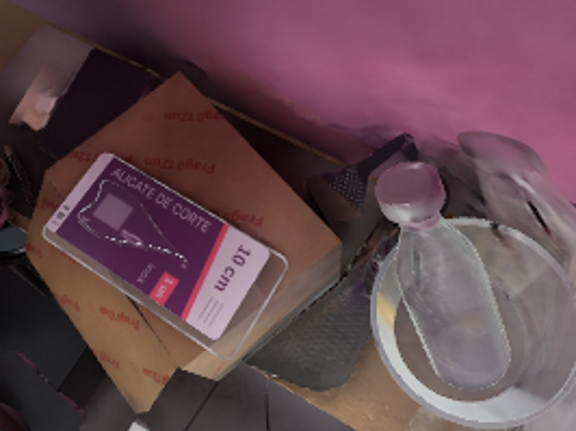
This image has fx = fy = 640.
<question>I need the length of the purple nipper package near x=187, y=273. I need it in centimeters. Digits only.</question>
<answer>20.0</answer>
<question>What is the distance between the camera and the purple nipper package near x=187, y=273? I need it in centimeters. Digits only.</question>
<answer>52.5</answer>
<question>Would you mind estimating how wide the purple nipper package near x=187, y=273 is? I need it in centimeters. Digits only.</question>
<answer>9.4</answer>
<question>How far is the cardboard box near x=200, y=172 from me, looking through this camera? I need it in centimeters. Digits only.</question>
<answer>57.3</answer>
